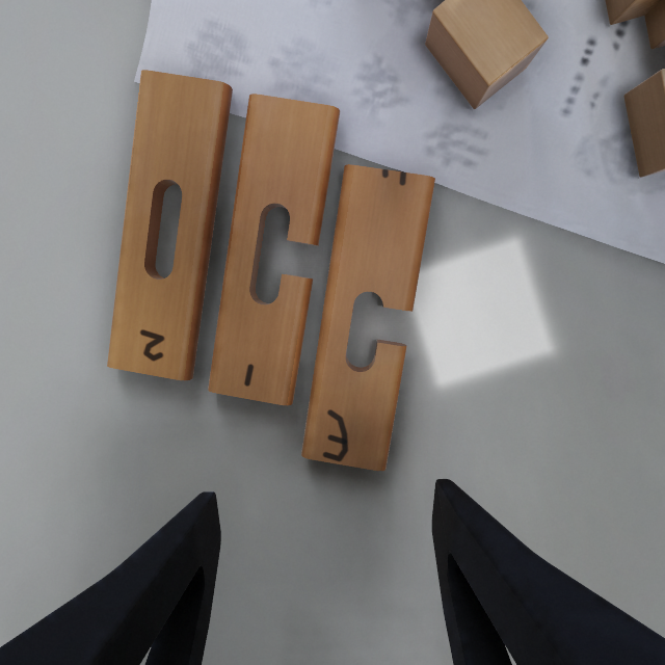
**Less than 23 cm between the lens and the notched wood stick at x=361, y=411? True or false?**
true

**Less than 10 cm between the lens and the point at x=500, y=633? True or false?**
true

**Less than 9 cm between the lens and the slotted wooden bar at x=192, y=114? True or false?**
false

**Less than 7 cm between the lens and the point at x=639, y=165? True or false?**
false

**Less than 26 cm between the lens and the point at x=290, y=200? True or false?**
true

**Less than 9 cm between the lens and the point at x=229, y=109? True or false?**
false

